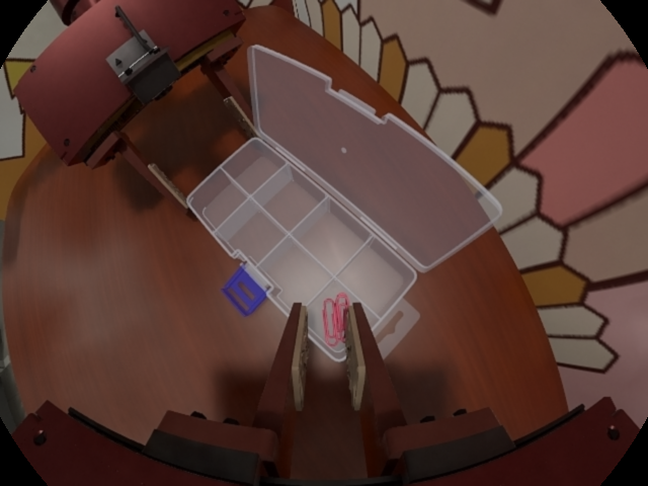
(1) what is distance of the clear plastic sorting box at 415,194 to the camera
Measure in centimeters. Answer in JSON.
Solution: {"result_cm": 9.8}
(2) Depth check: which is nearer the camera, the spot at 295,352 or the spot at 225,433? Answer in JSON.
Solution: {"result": "spot at 225,433"}
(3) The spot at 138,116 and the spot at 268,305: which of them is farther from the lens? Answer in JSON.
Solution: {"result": "spot at 138,116"}
